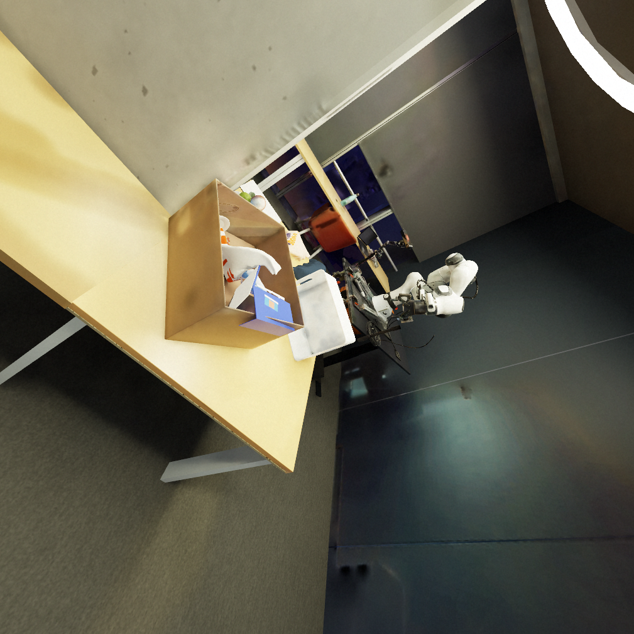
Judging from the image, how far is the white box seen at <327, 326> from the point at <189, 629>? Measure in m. 1.42 m.
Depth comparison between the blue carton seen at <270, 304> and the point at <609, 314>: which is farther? The point at <609, 314>.
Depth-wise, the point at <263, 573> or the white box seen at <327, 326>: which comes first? The white box seen at <327, 326>.
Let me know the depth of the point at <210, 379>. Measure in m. 0.93 m.
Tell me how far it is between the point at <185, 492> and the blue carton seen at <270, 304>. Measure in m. 1.20 m.
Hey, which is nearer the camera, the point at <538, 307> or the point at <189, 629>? The point at <189, 629>.
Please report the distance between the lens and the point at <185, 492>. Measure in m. 1.50 m.
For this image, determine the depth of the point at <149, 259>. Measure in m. 0.88 m.
